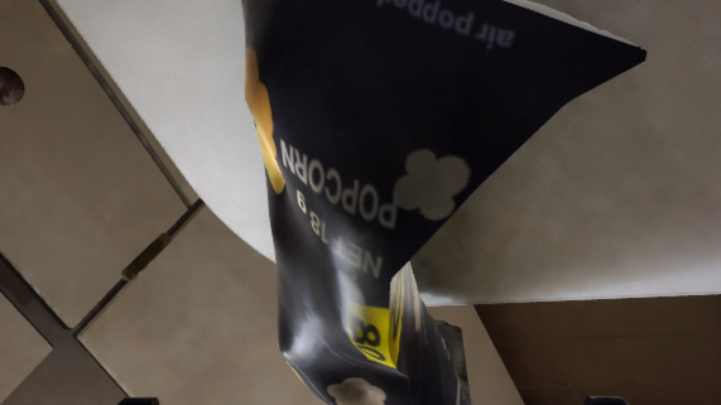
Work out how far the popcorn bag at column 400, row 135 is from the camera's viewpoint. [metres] around 0.13 metres
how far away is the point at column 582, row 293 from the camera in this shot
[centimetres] around 23 centimetres
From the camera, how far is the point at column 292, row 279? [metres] around 0.18 metres
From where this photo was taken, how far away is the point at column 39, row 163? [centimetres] around 64 centimetres
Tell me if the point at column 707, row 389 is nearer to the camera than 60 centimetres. nope
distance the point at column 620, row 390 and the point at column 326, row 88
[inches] around 56 inches
